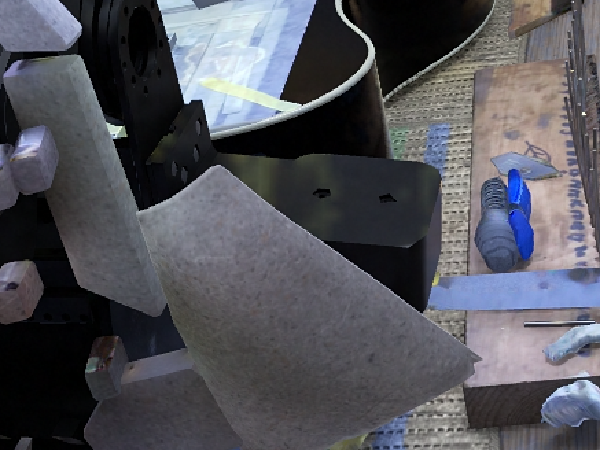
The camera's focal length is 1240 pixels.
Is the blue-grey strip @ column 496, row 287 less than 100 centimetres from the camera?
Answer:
Yep.
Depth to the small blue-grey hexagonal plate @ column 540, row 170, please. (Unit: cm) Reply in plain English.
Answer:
I'd estimate 63.7 centimetres.
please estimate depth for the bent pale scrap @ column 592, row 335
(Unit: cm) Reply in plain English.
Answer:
51.0 centimetres from the camera.
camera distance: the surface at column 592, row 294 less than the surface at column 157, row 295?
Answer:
Nope.
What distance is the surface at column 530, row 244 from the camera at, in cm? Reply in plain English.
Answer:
57.0 centimetres from the camera.
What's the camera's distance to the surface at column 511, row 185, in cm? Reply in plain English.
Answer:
Looks like 59.4 centimetres.
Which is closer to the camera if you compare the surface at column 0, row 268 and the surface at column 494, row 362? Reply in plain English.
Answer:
The surface at column 0, row 268, I think.
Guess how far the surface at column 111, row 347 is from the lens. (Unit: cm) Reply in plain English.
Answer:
Roughly 31.3 centimetres.
